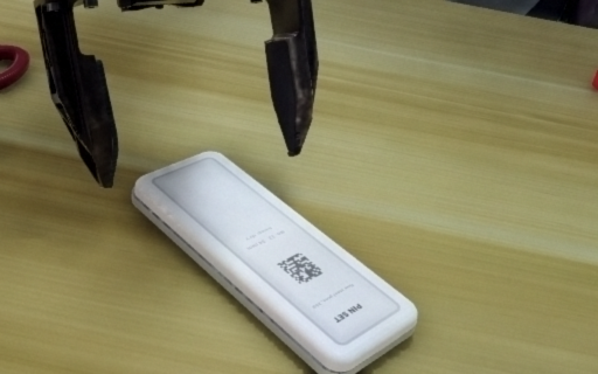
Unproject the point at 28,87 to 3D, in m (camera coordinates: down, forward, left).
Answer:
(-0.052, 0.430, 0.140)

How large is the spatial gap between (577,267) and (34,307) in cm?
23.1

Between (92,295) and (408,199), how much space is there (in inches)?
6.13

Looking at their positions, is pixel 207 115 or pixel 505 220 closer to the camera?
pixel 505 220

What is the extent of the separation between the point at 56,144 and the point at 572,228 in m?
0.248

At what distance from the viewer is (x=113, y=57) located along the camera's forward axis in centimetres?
46.6

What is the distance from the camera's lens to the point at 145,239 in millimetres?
348

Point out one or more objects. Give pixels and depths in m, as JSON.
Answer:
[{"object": "red-handled scissors", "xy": [13, 70], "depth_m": 0.426}, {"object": "white slab", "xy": [290, 297], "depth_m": 0.313}]

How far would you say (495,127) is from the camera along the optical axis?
0.459m

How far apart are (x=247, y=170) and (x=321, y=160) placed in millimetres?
39

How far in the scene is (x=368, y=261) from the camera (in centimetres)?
35.5

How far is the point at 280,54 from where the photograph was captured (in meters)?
0.365

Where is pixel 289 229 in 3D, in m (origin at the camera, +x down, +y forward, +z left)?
(0.018, 0.345, 0.004)

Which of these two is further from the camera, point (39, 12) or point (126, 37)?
point (126, 37)

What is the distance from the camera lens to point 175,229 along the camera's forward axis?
0.343 metres

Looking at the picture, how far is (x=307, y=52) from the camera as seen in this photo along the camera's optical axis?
1.203ft

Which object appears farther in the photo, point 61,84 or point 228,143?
point 228,143

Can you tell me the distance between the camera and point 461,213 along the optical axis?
1.284ft
